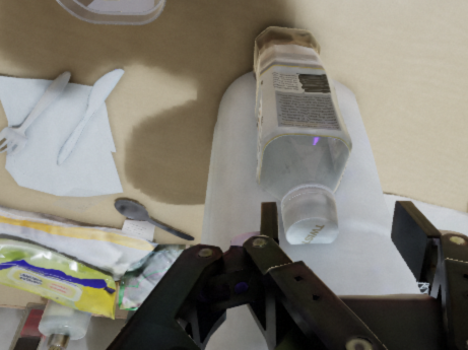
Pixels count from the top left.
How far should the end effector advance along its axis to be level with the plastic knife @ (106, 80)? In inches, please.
about 8.2 in
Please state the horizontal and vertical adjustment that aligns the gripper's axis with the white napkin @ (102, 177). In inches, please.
left 9.6 in, down 2.6 in
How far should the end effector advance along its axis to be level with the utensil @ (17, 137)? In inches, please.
about 9.2 in
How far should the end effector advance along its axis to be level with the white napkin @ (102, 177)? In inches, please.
about 10.4 in
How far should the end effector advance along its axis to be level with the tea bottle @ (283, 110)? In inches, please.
about 2.8 in
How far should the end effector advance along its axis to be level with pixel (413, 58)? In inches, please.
about 8.5 in
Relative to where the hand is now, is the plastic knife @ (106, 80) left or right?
left
